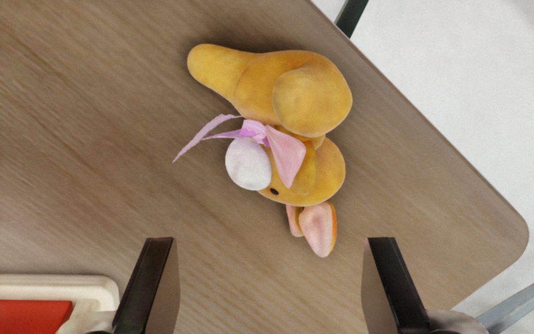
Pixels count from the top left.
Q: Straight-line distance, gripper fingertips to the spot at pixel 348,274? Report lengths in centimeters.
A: around 8.9 centimetres
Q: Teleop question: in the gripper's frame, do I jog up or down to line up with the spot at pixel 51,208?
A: down
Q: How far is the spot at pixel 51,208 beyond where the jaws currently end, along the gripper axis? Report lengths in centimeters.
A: around 6.3 centimetres
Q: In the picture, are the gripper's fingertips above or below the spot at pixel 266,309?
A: above
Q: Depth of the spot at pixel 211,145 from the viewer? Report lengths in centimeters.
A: around 19.5 centimetres
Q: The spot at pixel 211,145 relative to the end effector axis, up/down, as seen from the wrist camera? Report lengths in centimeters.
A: up 0.9 centimetres
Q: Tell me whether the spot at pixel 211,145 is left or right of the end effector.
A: left
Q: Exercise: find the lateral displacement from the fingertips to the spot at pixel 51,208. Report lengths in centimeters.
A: left 8.6 centimetres
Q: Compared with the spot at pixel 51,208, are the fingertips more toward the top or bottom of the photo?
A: bottom
